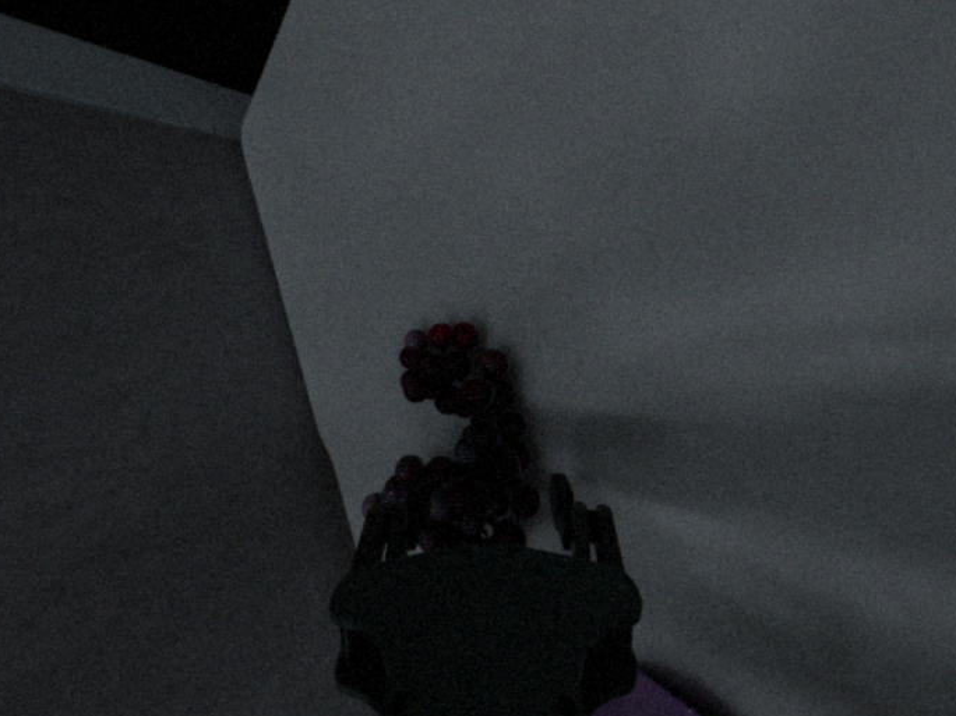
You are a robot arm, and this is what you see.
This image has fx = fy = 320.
The approach-axis offset between the TCP and point (78, 274) is 0.16 m.
From the hand's current position, point (78, 274) is to the left.
Point (440, 80) lies at roughly 0.18 m from the camera.
In the pointing direction, the distance still to close between the jaws and point (469, 284) is 0.06 m.
Measured against the claw, point (440, 80) lies left.
